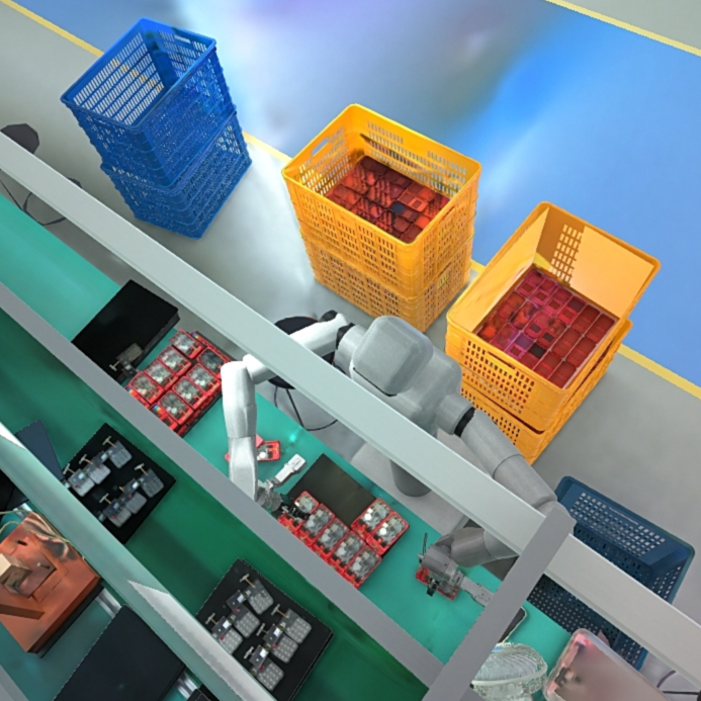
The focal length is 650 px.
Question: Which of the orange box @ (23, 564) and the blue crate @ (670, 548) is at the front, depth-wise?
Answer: the orange box

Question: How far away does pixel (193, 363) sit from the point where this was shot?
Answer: 7.4 feet

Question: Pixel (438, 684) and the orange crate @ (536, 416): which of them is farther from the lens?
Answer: the orange crate @ (536, 416)

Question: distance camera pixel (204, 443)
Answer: 7.1 feet

